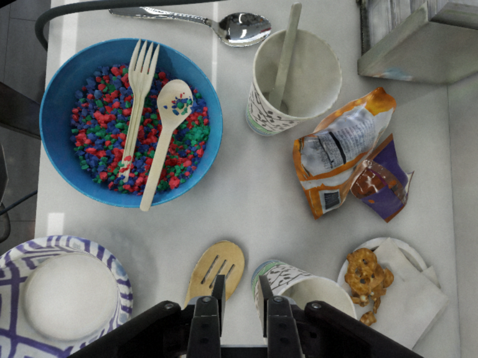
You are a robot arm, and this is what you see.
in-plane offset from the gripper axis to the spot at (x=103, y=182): 15 cm left / 8 cm up
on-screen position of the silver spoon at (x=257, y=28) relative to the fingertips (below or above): above
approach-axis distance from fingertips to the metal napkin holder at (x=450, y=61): 14 cm
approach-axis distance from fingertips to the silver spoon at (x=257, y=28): 14 cm
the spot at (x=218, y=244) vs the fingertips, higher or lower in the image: higher
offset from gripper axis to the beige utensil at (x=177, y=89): 7 cm left / 18 cm up
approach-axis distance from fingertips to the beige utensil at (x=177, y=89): 10 cm
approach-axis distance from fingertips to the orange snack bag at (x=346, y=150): 10 cm
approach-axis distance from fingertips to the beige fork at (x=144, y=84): 7 cm
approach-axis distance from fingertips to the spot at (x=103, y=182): 8 cm
